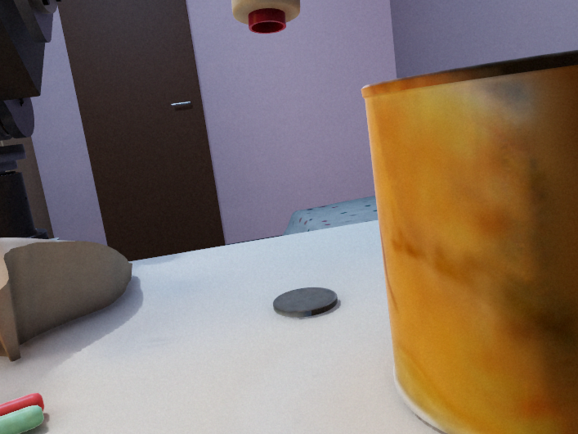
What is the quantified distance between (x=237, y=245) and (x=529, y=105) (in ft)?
1.284

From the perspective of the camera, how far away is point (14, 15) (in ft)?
2.161

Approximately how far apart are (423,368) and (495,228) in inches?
2.48

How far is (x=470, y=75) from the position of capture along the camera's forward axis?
0.148m

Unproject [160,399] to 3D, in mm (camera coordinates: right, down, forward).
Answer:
(-60, 85, 239)

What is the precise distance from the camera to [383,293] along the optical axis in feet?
1.088

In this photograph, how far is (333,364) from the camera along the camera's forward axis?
0.249 m

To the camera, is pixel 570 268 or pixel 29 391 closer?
pixel 570 268

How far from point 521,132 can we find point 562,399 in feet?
0.280

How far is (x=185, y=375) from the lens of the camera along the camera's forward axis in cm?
25.8

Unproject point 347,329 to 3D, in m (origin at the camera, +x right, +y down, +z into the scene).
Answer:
(0.032, 0.063, 0.286)

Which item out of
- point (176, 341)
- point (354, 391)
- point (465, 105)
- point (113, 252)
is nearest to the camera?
point (465, 105)

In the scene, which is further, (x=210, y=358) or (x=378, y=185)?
(x=210, y=358)

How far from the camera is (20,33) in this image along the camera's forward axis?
0.669 metres

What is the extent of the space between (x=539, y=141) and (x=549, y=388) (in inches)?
3.07

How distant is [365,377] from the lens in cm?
23.4

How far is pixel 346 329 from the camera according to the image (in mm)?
286
